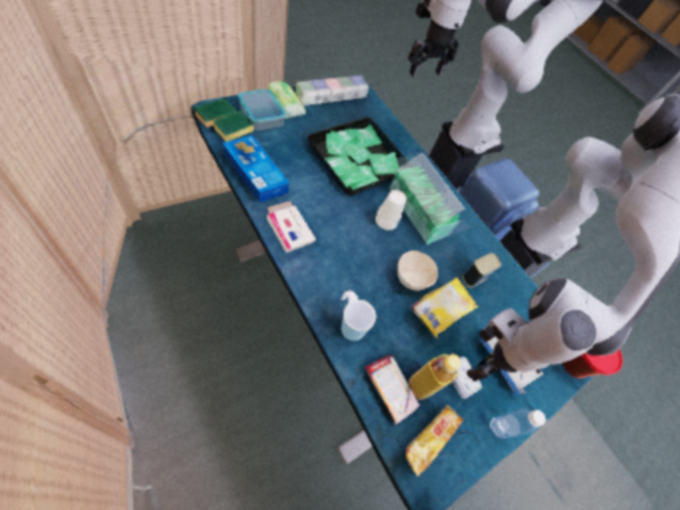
1. What's the camera's distance to the blue cookie box at <257, 167>?
[A] 175.6 cm [B] 76.5 cm [C] 50.5 cm [D] 115.9 cm
[D]
2. Is point <650, 220> nearer to the camera than the light blue mug at <354, 322>, or the other way round?
[A] the light blue mug at <354, 322> [B] point <650, 220>
[B]
3. Let me know the depth of the clear tea box at <416, 174>.
[A] 174.9 cm [B] 116.1 cm
[B]
4. How far is point <31, 435> from me, looking through this camera?
[A] 76.3 cm [B] 139.4 cm [C] 41.8 cm [D] 22.9 cm
[A]
